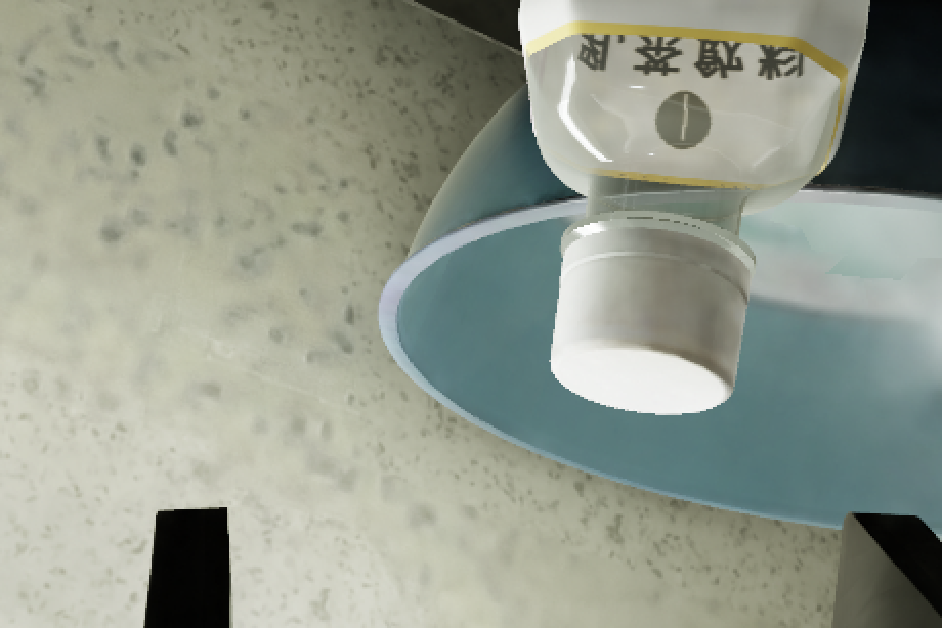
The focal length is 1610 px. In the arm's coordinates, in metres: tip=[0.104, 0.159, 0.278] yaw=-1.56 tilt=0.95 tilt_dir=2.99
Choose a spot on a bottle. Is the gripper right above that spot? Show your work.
Bottle: pixel (728, 35)
Where the gripper would land: above the picture
Offset right in the picture ≈ 0.027 m
Offset up in the picture ≈ -0.060 m
Picture right, in the arm's axes = (cos(yaw), sin(yaw)) = (cos(-1.56), sin(-1.56)) = (0.011, -1.000)
Picture up, in the arm's axes = (-sin(yaw), cos(yaw)) = (1.000, 0.011)
Move = offset right · picture right + offset up · picture up = 0.027 · (0.011, -1.000) + (-0.060) · (1.000, 0.011) = (-0.060, -0.028) m
Target = tip + move = (0.104, 0.159) + (-0.060, -0.028) = (0.044, 0.131) m
Distance to move = √((-0.060)² + (-0.028)²) = 0.066 m
Lined up (within 0.02 m)? 0.066 ≥ 0.02, so no
